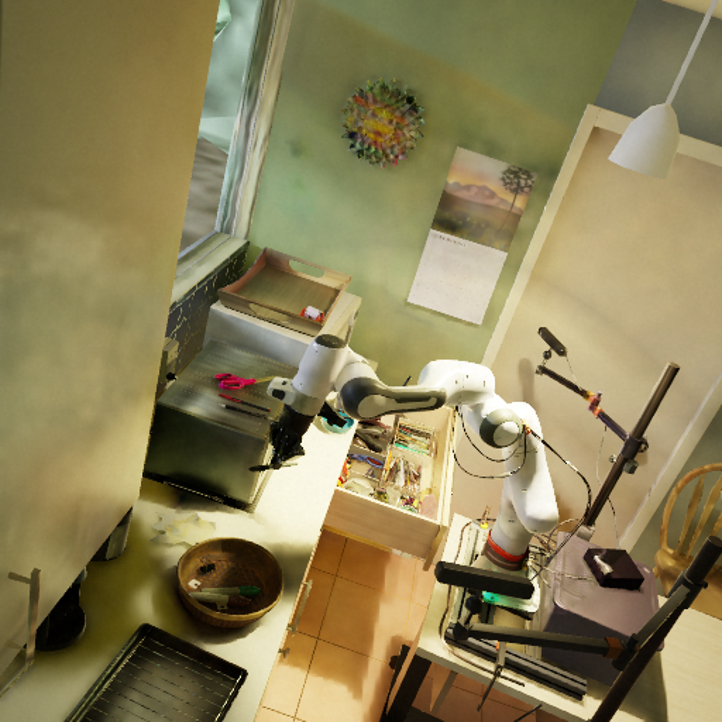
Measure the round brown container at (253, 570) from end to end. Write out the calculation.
Real span: about 24.9 cm
Edge pixels: (177, 582), (283, 582)
Span in pixels = 283 - 177 = 106 px
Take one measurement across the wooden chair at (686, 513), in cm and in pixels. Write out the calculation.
Real span: about 46.8 cm
Edge pixels: (660, 578), (706, 465)
Span in pixels = sqrt((706 - 660)^2 + (578 - 465)^2) = 122 px
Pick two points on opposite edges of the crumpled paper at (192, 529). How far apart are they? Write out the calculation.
Real span: about 15.9 cm
Edge pixels: (152, 526), (215, 531)
Span in pixels = sqrt((215 - 152)^2 + (531 - 526)^2) = 63 px
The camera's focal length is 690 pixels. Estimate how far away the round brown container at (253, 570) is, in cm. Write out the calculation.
Distance from the camera = focal length * real span / span in pixels = 690 * 24.9 / 106 = 162.1 cm
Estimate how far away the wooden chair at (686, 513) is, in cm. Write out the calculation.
Distance from the camera = focal length * real span / span in pixels = 690 * 46.8 / 122 = 264.7 cm
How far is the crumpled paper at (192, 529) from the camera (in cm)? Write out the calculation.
Distance from the camera = focal length * real span / span in pixels = 690 * 15.9 / 63 = 174.1 cm
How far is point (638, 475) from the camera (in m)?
2.92
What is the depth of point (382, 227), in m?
2.65
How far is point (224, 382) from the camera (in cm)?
192.3
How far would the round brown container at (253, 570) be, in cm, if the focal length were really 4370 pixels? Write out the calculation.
Distance from the camera = focal length * real span / span in pixels = 4370 * 24.9 / 106 = 1026.5 cm
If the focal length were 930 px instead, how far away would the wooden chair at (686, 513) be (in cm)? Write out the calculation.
Distance from the camera = focal length * real span / span in pixels = 930 * 46.8 / 122 = 356.8 cm
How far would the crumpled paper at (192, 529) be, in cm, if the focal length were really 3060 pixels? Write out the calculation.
Distance from the camera = focal length * real span / span in pixels = 3060 * 15.9 / 63 = 772.3 cm
